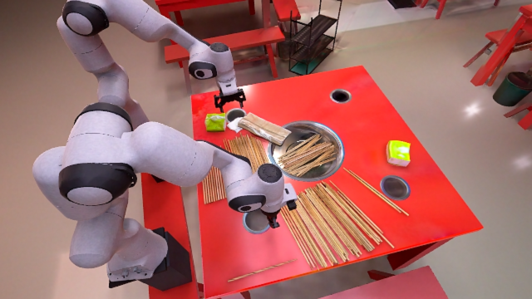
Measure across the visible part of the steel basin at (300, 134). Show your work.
Real size ≈ 37.6 cm
Edges: (267, 151), (344, 151)
Size in pixels = 344 - 267 = 77 px
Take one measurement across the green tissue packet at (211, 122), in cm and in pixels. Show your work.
Real size ≈ 11.1 cm
Edges: (204, 122), (225, 122)
Size in pixels = 225 - 204 = 21 px
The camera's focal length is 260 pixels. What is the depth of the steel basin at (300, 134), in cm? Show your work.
Depth = focal length × real size / size in pixels = 260 × 37.6 / 77 = 127.0 cm
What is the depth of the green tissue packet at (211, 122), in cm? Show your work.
Depth = focal length × real size / size in pixels = 260 × 11.1 / 21 = 137.4 cm
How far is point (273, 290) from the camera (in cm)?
156.9
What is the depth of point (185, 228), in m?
1.397
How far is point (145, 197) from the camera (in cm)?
152.3
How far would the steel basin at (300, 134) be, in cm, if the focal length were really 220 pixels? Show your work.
Depth = focal length × real size / size in pixels = 220 × 37.6 / 77 = 107.4 cm
